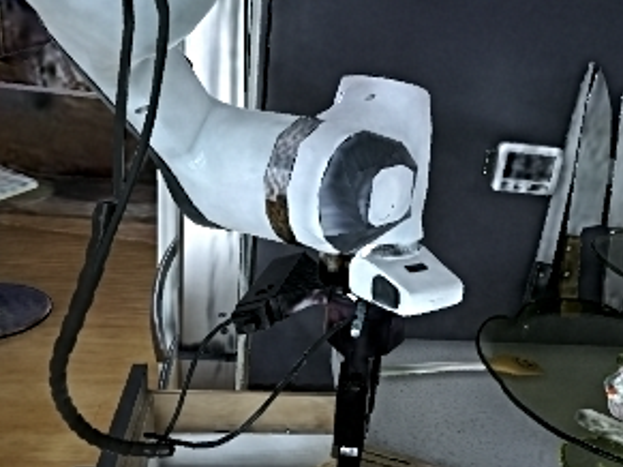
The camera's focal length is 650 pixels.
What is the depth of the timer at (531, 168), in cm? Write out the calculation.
True span ~ 8.6 cm
Endpoints: (492, 165), (560, 171)
Apparent span = sqrt((560 - 492)**2 + (171 - 165)**2) = 68 px
Distance from the camera = focal length * true span / apparent span = 650 * 8.6 / 68 = 82.2 cm
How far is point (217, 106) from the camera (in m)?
0.483
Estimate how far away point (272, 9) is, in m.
0.718
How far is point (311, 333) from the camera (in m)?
0.875
